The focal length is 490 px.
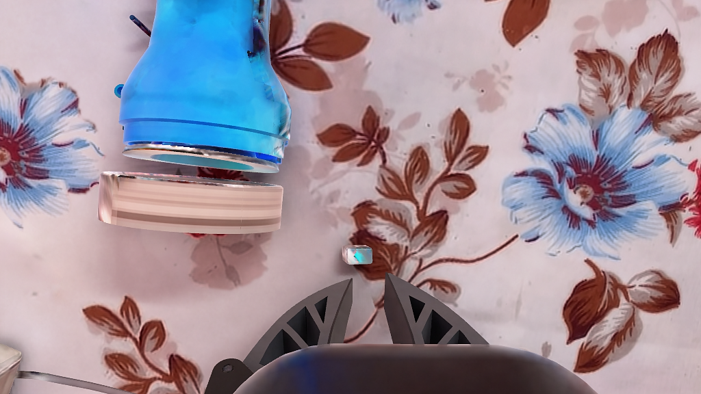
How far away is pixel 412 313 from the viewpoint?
147mm

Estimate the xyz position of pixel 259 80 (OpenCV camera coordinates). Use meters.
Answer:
(-0.030, -0.039, 0.162)

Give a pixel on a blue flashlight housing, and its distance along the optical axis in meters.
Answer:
(194, 93), 0.150 meters

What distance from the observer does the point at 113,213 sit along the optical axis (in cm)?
15.0

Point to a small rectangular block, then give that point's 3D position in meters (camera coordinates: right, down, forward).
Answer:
(351, 251), at (0.000, 0.021, 0.192)

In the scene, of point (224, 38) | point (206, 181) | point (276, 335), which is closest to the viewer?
point (276, 335)

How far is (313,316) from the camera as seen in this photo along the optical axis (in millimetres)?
147

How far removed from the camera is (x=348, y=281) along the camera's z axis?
0.17 meters

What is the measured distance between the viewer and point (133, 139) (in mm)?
157

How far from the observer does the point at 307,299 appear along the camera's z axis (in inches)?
6.21

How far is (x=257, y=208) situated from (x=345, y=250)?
0.05m

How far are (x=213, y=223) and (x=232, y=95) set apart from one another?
4.0 centimetres

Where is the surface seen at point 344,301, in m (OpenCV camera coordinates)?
(-0.002, 0.035, 0.161)

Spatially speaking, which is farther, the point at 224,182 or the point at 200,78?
the point at 224,182

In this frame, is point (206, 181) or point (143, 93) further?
point (206, 181)

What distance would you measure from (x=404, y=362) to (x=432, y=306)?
4.69 inches

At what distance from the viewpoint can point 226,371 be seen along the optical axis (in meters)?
0.11

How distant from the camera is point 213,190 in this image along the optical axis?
0.486ft
